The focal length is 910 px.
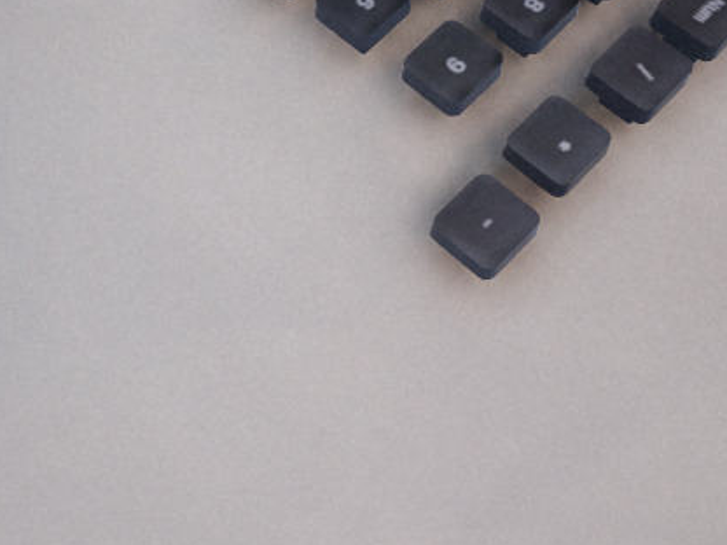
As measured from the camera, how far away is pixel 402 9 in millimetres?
191

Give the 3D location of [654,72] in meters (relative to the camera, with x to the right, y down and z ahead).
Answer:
(0.057, -0.039, 0.185)

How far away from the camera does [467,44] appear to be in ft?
0.613

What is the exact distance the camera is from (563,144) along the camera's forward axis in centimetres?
17.9

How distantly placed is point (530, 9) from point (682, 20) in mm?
30

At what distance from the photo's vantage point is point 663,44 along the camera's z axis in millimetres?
186

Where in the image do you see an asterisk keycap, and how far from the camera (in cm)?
(556, 151), 17.8 cm

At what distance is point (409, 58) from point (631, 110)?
45 mm

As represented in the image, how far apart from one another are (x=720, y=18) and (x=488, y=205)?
63mm

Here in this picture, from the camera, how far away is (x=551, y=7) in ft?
0.624

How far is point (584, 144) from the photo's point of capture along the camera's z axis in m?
0.178

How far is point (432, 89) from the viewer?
18.3cm

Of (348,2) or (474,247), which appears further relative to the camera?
(348,2)

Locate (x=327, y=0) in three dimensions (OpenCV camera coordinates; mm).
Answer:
(-8, -56, 191)

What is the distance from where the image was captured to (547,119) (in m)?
0.180

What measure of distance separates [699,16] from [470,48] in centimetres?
4.6
